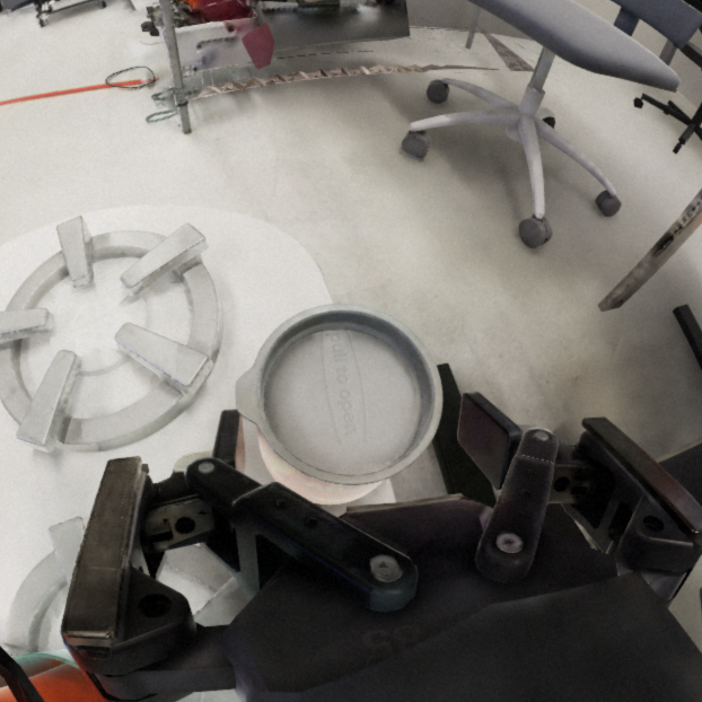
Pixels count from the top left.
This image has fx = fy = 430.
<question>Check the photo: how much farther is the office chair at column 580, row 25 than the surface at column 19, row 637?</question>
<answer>48.1 cm</answer>
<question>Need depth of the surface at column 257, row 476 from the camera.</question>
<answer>17.7 cm</answer>
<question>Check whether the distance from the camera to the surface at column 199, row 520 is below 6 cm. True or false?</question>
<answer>false</answer>
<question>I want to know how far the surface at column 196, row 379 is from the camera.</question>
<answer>16.9 cm</answer>
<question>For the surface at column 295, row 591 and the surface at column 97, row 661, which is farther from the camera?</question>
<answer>the surface at column 295, row 591</answer>
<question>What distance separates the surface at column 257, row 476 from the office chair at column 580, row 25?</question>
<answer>96.0 cm</answer>
